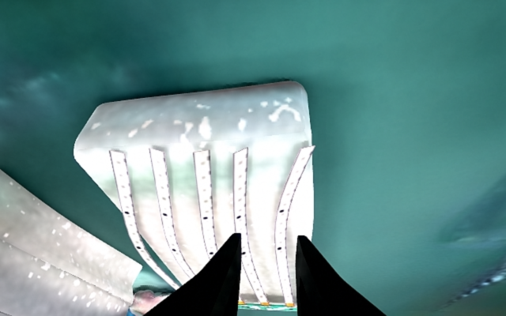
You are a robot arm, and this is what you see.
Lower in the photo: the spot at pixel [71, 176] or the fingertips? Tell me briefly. The fingertips are lower in the photo.
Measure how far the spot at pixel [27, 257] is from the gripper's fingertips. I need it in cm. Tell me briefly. The spot at pixel [27, 257] is 26.6 centimetres away.
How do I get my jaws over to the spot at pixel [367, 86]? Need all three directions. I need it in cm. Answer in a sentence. Shift 5.6 centimetres to the right, 3.9 centimetres up and 9.6 centimetres forward.
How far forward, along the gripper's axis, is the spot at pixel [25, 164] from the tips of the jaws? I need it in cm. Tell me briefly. Roughly 13.0 centimetres ahead of the tips.
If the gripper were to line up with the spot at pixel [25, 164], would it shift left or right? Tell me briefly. The answer is left.
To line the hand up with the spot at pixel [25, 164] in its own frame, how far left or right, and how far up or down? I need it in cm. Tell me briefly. Move 20.6 centimetres to the left and 3.9 centimetres down.
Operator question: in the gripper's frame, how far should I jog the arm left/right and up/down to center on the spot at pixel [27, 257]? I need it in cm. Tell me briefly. Move 21.3 centimetres to the left and 12.0 centimetres down.
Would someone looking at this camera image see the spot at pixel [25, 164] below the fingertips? No.
